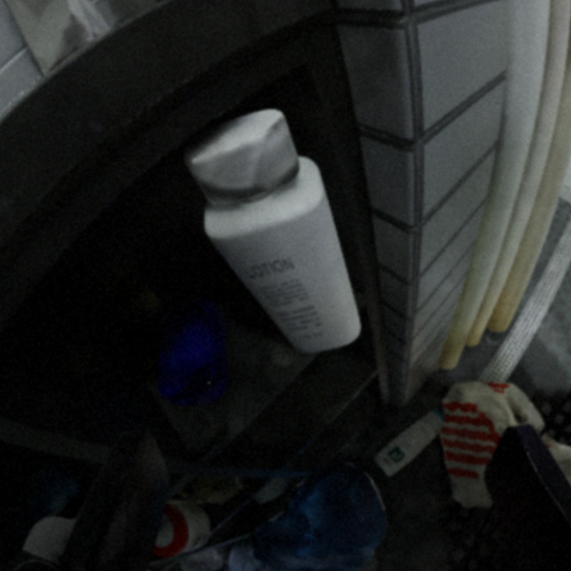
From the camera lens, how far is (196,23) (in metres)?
0.095

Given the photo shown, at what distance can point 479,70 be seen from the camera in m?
0.167

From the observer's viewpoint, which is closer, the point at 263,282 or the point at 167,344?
the point at 263,282

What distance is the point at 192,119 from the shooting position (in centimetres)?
12.4

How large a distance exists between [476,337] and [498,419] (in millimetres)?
248

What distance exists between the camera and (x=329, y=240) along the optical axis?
187mm

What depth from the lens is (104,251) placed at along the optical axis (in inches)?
12.80

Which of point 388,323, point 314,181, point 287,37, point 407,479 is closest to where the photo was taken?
point 287,37

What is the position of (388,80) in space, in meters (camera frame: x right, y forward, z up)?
(0.050, 0.143, 0.105)

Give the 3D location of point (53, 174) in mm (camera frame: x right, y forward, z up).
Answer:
(-81, 94, 40)

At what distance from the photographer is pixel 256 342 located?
338mm

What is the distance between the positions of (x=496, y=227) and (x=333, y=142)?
286 mm

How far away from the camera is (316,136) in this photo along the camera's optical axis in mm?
188

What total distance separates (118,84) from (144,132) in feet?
0.080

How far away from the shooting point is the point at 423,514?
64.7cm

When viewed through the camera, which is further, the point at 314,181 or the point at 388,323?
the point at 388,323

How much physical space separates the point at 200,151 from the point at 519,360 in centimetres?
97.6
